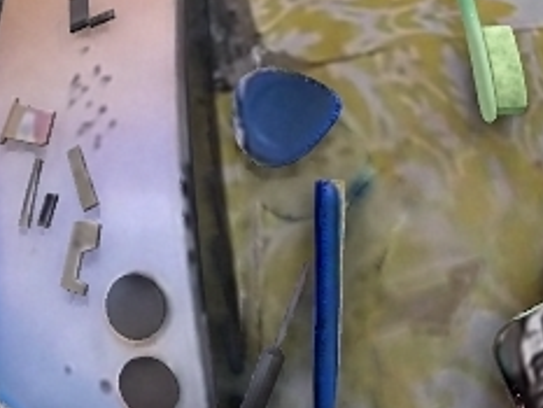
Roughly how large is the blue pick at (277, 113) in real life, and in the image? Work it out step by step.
Real size: about 2.9 cm
Endpoints: (242, 149), (312, 79)
Size in the image = sqrt((312 - 242)^2 + (149 - 79)^2) = 99 px
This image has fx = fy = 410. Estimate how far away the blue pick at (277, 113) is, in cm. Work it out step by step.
Depth = focal length * real size / size in the image = 410 * 2.9 / 99 = 12.0 cm
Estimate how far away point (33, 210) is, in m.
0.106
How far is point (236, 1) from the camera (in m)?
0.126
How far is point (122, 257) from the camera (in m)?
0.102
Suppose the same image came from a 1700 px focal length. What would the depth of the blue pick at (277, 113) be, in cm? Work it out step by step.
Depth = focal length * real size / size in the image = 1700 * 2.9 / 99 = 49.8 cm
